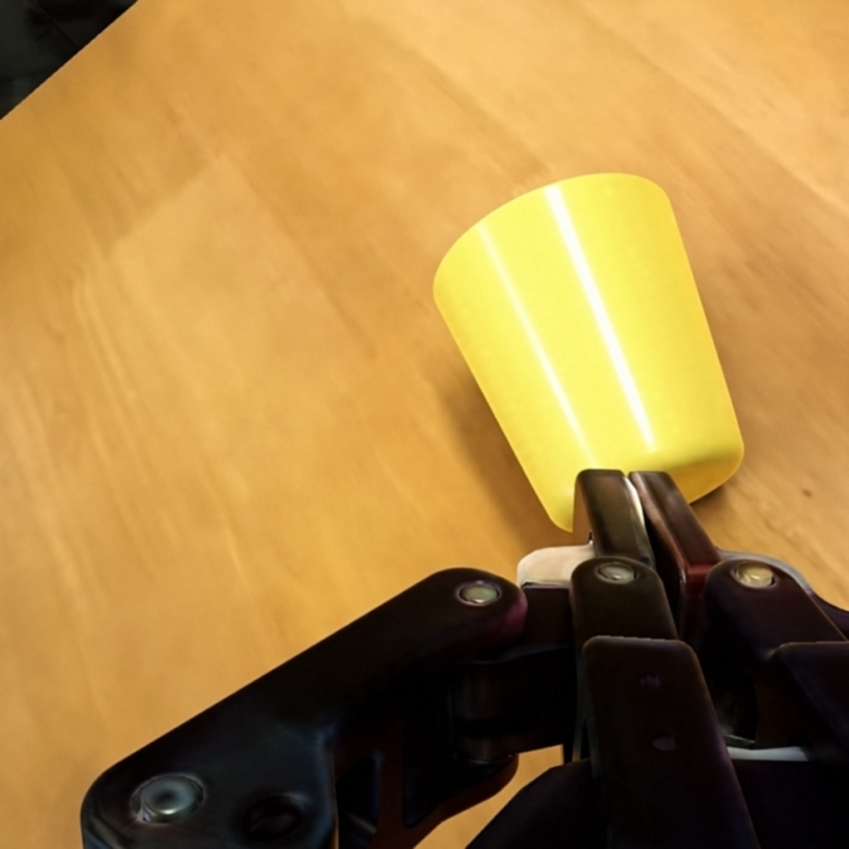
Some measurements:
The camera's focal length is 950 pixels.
[INFO] planar fingertip move to the yellow cup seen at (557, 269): Left by 1 mm and up by 27 mm
[INFO] end effector lateral offset to point (343, 479): Left by 68 mm
[INFO] Vertical direction from the tool axis to point (77, 667) in wrist view: Down
[INFO] L/R of point (77, 667) w.r.t. gripper: Left
[INFO] gripper-frame in-plane fingertip move to point (0, 236): Left by 259 mm and up by 1 mm
